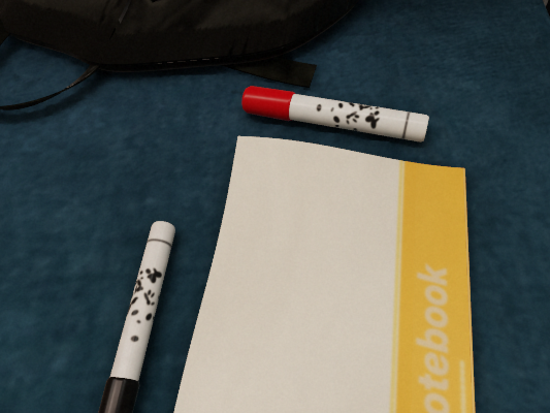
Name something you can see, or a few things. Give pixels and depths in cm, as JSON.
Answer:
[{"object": "white marker", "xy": [136, 323], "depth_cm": 28.2}]

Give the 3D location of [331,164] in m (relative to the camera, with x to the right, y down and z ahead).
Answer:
(0.039, -0.029, 0.314)

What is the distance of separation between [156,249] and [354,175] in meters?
0.142

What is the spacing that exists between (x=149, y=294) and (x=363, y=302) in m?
0.133

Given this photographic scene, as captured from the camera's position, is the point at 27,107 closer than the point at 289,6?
No

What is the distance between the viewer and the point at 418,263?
0.285 metres

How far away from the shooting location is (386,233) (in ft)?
0.965

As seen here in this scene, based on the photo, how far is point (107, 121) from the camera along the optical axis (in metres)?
0.392

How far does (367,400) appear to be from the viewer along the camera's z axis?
0.247 meters

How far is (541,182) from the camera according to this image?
310mm

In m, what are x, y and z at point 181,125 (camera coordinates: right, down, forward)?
(-0.077, -0.066, 0.379)

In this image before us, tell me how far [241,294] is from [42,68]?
311 millimetres

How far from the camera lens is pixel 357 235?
292 millimetres

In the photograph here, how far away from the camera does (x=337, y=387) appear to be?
0.816 feet

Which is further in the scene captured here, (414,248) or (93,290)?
(93,290)

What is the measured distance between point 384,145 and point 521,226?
0.110 metres

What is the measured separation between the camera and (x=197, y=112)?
384mm
